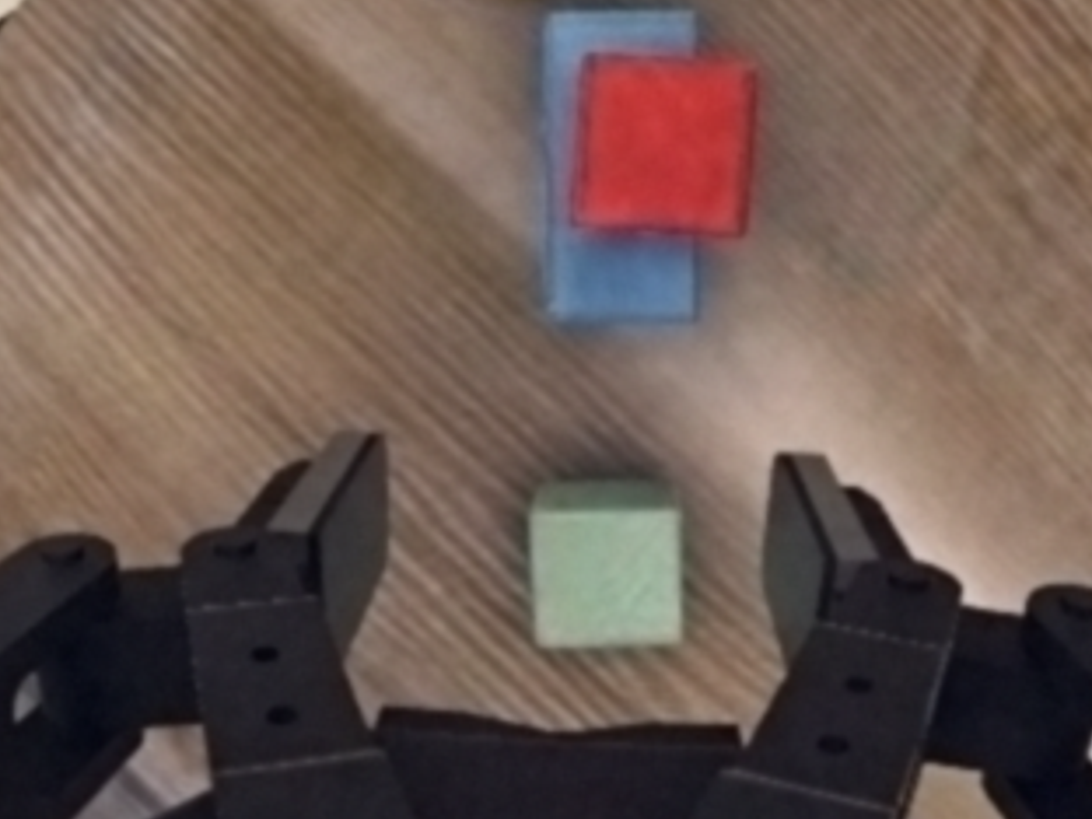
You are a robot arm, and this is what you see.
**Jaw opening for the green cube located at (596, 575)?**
Roughly 3.0 centimetres

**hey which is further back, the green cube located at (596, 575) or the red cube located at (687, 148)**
The green cube

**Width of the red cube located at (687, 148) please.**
Roughly 2.9 centimetres

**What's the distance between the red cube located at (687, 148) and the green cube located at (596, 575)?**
Roughly 8.8 centimetres

